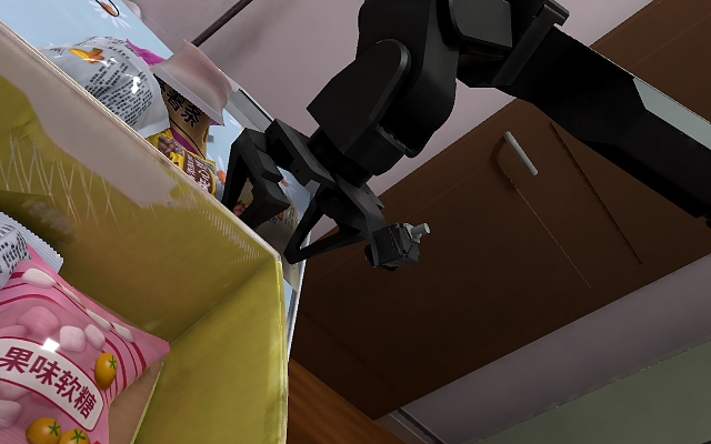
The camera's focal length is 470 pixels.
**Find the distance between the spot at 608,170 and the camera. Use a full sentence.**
The image puts the spot at 608,170 at a depth of 1.28 meters.

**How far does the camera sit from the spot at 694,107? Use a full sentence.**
The spot at 694,107 is at a depth of 1.18 meters.

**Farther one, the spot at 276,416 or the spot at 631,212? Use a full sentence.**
When the spot at 276,416 and the spot at 631,212 are compared by camera distance, the farther is the spot at 631,212.

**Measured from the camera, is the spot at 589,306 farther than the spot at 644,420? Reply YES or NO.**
YES.

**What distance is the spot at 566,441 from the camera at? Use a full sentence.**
The range from the camera to the spot at 566,441 is 1.37 meters.

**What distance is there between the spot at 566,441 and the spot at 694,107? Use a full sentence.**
The distance of the spot at 566,441 from the spot at 694,107 is about 0.98 meters.

